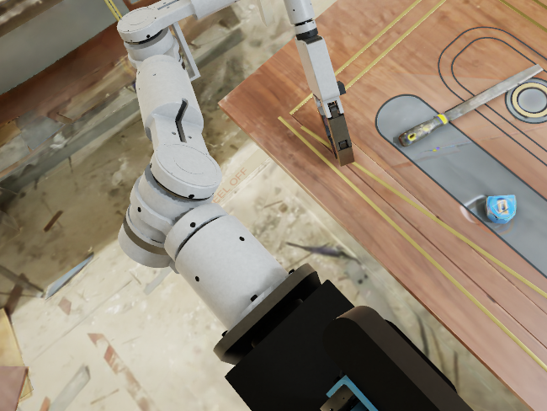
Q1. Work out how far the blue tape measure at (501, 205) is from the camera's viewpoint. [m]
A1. That's 1.15 meters.

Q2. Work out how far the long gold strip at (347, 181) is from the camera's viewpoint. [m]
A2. That's 1.26 meters.

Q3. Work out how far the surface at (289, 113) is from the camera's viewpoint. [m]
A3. That's 1.35 meters.

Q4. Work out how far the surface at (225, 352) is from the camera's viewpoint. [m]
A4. That's 0.66 meters.

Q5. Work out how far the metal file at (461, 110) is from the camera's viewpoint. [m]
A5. That's 1.27 meters.

